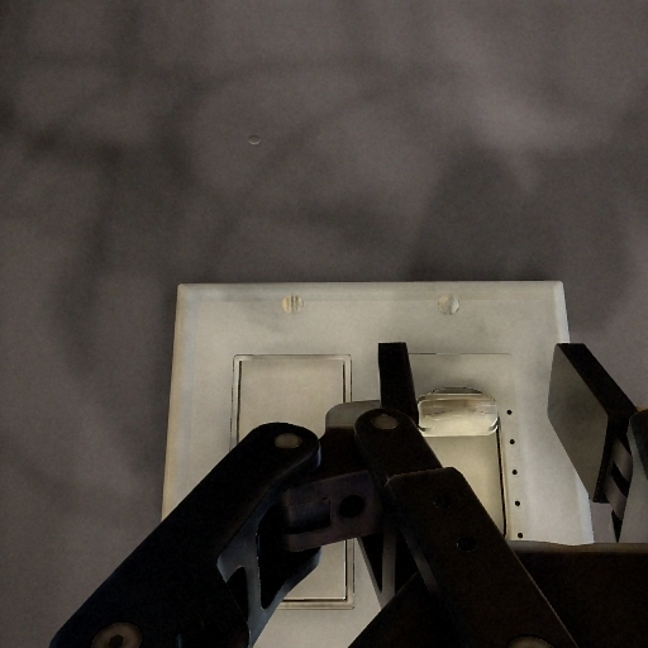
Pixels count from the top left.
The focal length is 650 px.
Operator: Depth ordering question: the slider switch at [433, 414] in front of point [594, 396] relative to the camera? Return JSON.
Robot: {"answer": false}
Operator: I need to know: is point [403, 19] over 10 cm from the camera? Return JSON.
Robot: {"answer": true}
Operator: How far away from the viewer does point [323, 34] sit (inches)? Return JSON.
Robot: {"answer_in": 8.9}
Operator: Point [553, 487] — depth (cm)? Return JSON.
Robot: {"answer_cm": 17.5}
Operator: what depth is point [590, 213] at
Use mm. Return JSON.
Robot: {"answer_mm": 204}
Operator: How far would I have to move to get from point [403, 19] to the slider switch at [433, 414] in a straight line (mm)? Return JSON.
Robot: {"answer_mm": 141}
